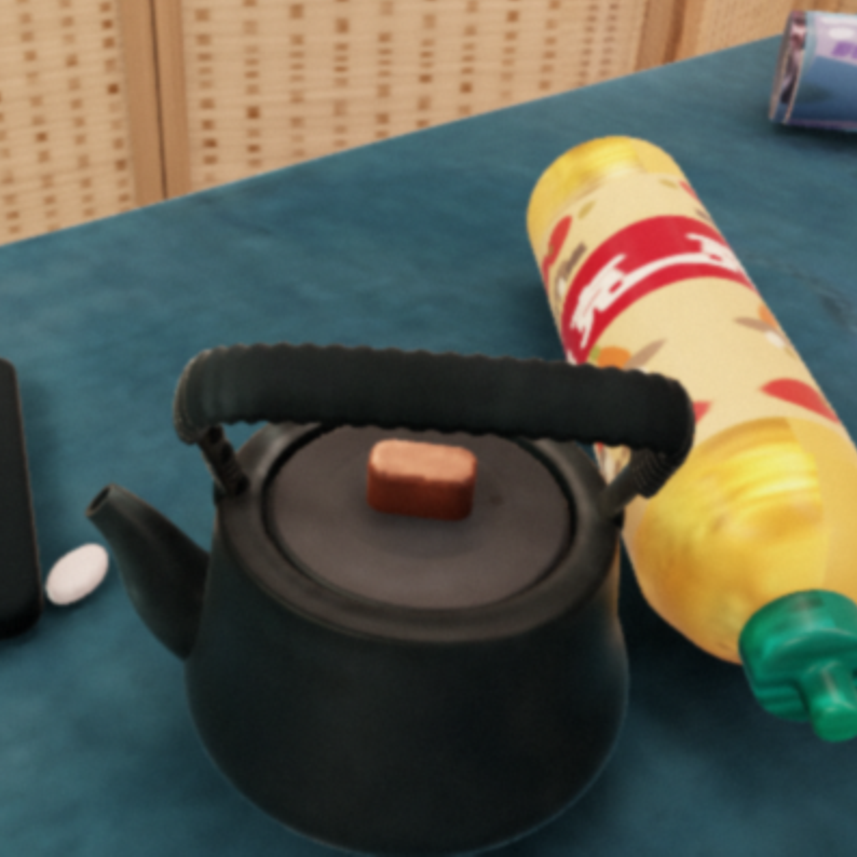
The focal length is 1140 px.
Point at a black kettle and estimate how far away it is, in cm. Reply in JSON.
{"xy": [508, 737], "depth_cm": 20.5}
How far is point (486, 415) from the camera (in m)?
0.155
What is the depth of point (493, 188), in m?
0.500
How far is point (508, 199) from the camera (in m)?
0.492
